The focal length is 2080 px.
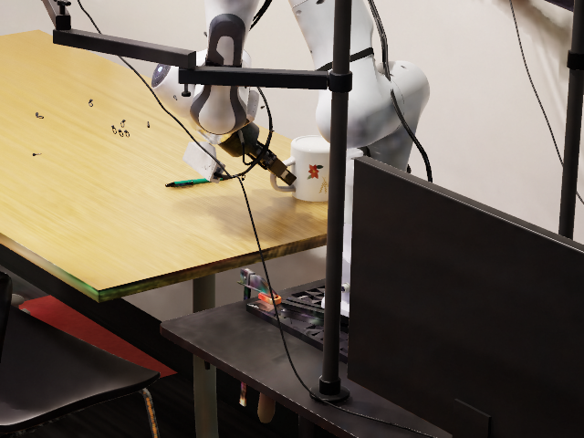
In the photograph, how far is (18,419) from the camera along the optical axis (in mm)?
3824

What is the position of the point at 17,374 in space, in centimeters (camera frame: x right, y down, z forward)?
(-53.1, 30.1, 402.7)

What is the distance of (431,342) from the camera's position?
289.4 centimetres

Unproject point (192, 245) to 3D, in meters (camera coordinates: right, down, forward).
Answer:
(-0.178, 0.046, 3.708)

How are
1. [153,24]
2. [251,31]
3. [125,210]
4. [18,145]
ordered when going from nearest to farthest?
[125,210] < [18,145] < [251,31] < [153,24]

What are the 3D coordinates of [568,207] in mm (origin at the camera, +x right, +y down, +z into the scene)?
(450, -19, 3382)

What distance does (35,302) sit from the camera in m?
5.516

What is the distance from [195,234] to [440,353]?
96.6cm

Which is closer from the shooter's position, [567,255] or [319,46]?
[567,255]

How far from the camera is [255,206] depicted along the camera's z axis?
12.801 feet

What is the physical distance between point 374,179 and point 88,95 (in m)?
1.761

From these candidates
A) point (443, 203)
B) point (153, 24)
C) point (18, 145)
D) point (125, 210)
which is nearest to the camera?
point (443, 203)

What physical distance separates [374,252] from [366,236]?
2.6 cm

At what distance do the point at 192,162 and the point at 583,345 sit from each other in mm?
1344

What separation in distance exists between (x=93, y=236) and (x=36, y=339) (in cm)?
47.1

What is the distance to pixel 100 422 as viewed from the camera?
4.837 metres

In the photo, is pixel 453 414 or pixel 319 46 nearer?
pixel 453 414

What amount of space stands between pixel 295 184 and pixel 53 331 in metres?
0.617

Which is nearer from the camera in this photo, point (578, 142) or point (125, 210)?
point (578, 142)

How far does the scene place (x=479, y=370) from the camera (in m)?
2.823

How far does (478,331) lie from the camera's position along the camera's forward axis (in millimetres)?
2808

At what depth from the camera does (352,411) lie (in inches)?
124.07

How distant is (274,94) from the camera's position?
4.568 m
